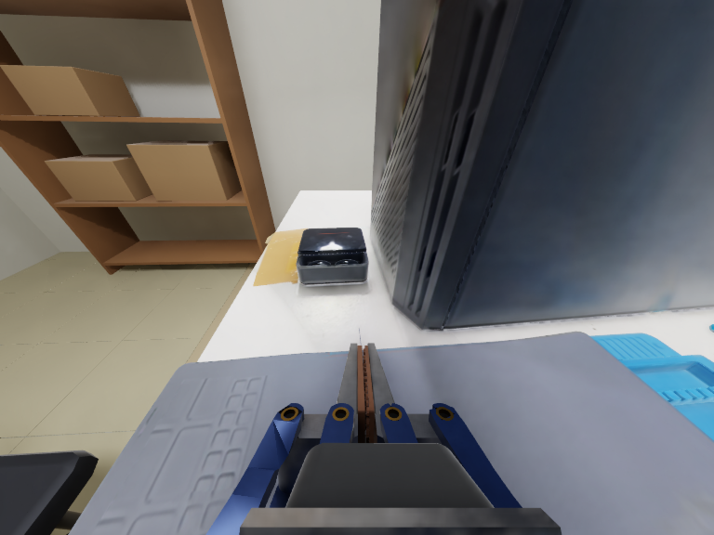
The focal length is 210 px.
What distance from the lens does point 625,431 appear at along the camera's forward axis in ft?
0.372

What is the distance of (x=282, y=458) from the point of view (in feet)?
0.204

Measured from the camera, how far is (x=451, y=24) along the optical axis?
91 millimetres

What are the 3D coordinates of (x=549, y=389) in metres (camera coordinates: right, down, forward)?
(0.122, 0.077, 0.132)

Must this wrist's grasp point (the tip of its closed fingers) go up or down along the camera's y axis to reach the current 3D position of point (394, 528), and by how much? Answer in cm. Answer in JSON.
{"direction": "up", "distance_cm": 3.9}

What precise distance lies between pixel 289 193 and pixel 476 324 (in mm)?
1651

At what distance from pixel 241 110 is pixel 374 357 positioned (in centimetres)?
158.4

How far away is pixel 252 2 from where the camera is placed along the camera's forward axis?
1.041m

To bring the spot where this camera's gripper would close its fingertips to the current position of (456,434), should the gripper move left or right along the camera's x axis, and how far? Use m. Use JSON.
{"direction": "right", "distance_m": 0.028}

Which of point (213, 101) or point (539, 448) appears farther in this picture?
point (213, 101)

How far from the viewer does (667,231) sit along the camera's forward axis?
5.49 inches

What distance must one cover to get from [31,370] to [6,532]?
120.2 centimetres

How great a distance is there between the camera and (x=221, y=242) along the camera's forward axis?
1721 millimetres

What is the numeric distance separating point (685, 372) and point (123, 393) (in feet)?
4.860

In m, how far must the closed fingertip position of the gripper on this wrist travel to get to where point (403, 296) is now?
0.070

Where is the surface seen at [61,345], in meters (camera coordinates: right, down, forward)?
(-1.480, 0.394, 1.048)

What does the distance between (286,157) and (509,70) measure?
1616 millimetres

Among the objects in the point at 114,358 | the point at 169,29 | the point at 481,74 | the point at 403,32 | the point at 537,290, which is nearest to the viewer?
the point at 481,74

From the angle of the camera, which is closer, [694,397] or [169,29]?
[694,397]

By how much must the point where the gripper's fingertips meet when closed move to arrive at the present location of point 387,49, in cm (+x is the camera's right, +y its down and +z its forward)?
(2.1, -23.7, 3.4)

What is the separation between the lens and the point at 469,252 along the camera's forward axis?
134 mm

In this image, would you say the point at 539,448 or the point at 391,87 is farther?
the point at 391,87

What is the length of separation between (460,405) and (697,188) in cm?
18.9

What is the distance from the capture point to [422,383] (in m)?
0.138

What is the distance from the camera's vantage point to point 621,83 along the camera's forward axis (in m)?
0.088

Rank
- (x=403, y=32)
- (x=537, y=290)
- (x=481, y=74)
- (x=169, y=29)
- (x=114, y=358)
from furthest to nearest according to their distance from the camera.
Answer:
(x=169, y=29)
(x=114, y=358)
(x=537, y=290)
(x=403, y=32)
(x=481, y=74)

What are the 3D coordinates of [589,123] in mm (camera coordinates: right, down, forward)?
(107, -66, 96)
